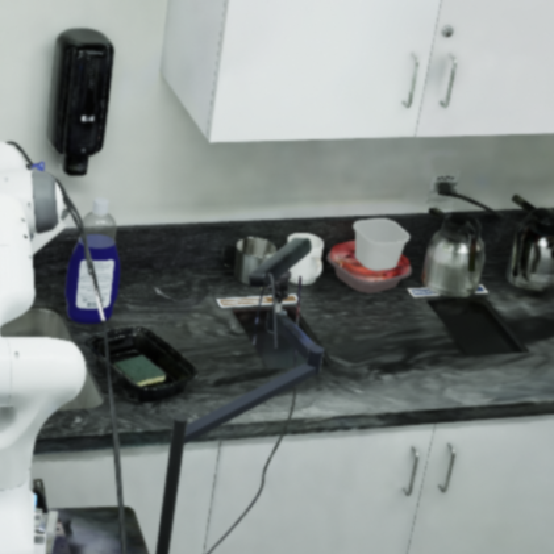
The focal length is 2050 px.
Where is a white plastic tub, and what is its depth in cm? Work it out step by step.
Pixel: (386, 246)
Edges: (355, 246), (407, 241)
Apparent size = √((407 - 355)² + (246 - 241)²) = 52 px
Physical size ≈ 11.5 cm
Distance from the camera = focal length · physical size / apparent size = 2050 · 11.5 / 52 = 453.4 cm
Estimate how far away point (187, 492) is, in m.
4.002
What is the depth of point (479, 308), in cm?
450.2
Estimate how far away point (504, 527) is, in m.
4.318
